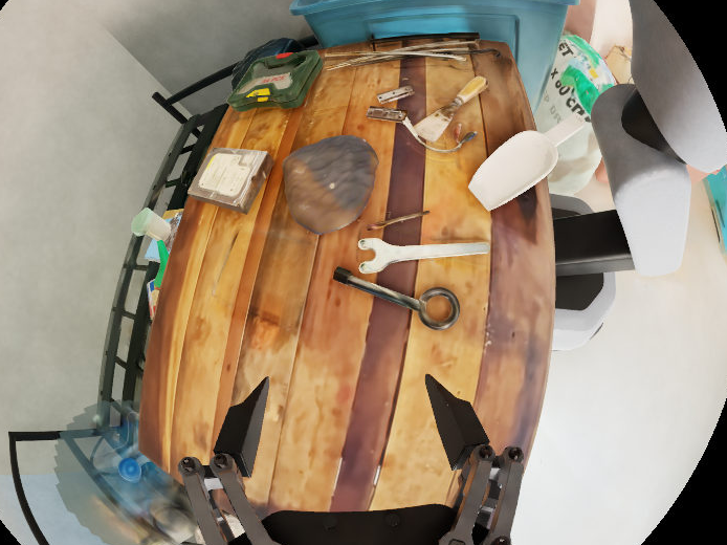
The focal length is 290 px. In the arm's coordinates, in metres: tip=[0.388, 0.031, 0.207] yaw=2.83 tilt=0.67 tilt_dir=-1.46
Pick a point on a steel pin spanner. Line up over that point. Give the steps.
Steel pin spanner: pixel (379, 260)
Spot straight below the gripper: (386, 358)
Offset right in the picture ≈ -0.004 m
Offset up in the picture ≈ 0.121 m
Picture right, in the arm's axes = (cos(yaw), sin(yaw)) = (cos(2.83), sin(2.83)) = (-0.952, 0.307)
Picture up, in the arm's axes = (-sin(yaw), cos(yaw)) = (-0.307, -0.952)
Move = offset right × picture right + offset up × picture up = -0.004 × (-0.952, 0.307) + 0.121 × (-0.307, -0.952) = (-0.033, -0.116) m
Goal = tip + move = (0.388, 0.031) + (-0.033, -0.116) = (0.355, -0.085) m
Length of the move = √((-0.033)² + (-0.116)²) = 0.121 m
Lined up to begin with (within 0.02 m)? 0.121 ≥ 0.02, so no
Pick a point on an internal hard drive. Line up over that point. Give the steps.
Internal hard drive: pixel (232, 172)
Spot straight below the gripper: (386, 358)
Offset right in the picture ≈ -0.236 m
Offset up in the picture ≈ 0.291 m
Picture right, in the arm's axes = (cos(yaw), sin(yaw)) = (cos(2.83), sin(2.83)) = (-0.952, 0.307)
Picture up, in the arm's axes = (-sin(yaw), cos(yaw)) = (-0.307, -0.952)
Move = offset right × picture right + offset up × picture up = -0.236 × (-0.952, 0.307) + 0.291 × (-0.307, -0.952) = (0.135, -0.349) m
Goal = tip + move = (0.388, 0.031) + (0.135, -0.349) = (0.523, -0.318) m
Length of the move = √(0.135² + (-0.349)²) = 0.374 m
Lined up to begin with (within 0.02 m)? 0.374 ≥ 0.02, so no
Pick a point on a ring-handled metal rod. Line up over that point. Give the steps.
Ring-handled metal rod: pixel (420, 309)
Spot straight below the gripper: (386, 358)
Offset right in the picture ≈ 0.042 m
Offset up in the picture ≈ 0.056 m
Picture right, in the arm's axes = (cos(yaw), sin(yaw)) = (cos(2.83), sin(2.83)) = (-0.952, 0.307)
Picture up, in the arm's axes = (-sin(yaw), cos(yaw)) = (-0.307, -0.952)
Move = offset right × picture right + offset up × picture up = 0.042 × (-0.952, 0.307) + 0.056 × (-0.307, -0.952) = (-0.057, -0.040) m
Goal = tip + move = (0.388, 0.031) + (-0.057, -0.040) = (0.331, -0.009) m
Length of the move = √((-0.057)² + (-0.040)²) = 0.070 m
Lined up to begin with (within 0.02 m)? 0.070 ≥ 0.02, so no
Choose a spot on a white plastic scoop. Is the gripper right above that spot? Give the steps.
White plastic scoop: pixel (511, 171)
Spot straight below the gripper: (386, 358)
Offset right in the picture ≈ 0.194 m
Offset up in the picture ≈ 0.234 m
Picture right, in the arm's axes = (cos(yaw), sin(yaw)) = (cos(2.83), sin(2.83)) = (-0.952, 0.307)
Picture up, in the arm's axes = (-sin(yaw), cos(yaw)) = (-0.307, -0.952)
Move = offset right × picture right + offset up × picture up = 0.194 × (-0.952, 0.307) + 0.234 × (-0.307, -0.952) = (-0.257, -0.163) m
Goal = tip + move = (0.388, 0.031) + (-0.257, -0.163) = (0.131, -0.132) m
Length of the move = √((-0.257)² + (-0.163)²) = 0.304 m
Lined up (within 0.02 m)? 0.304 ≥ 0.02, so no
